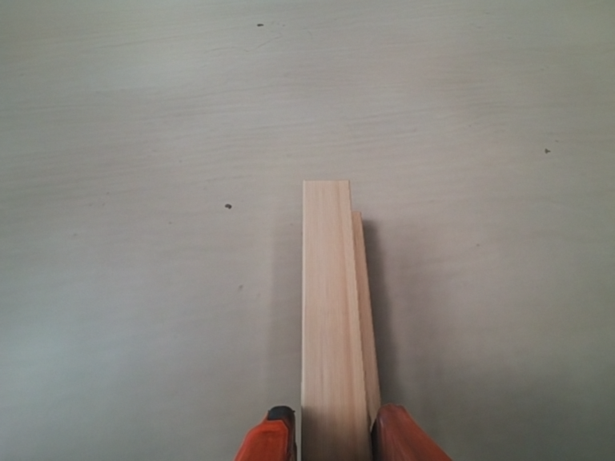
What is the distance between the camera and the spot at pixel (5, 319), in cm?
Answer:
roughly 13 cm
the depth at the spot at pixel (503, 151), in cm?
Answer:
roughly 17 cm
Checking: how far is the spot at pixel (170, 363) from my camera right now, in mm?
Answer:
roughly 117 mm
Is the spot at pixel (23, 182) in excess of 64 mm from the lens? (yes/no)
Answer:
yes
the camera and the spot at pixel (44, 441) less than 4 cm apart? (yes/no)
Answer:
no
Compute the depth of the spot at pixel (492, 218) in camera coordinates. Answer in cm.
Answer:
roughly 15 cm
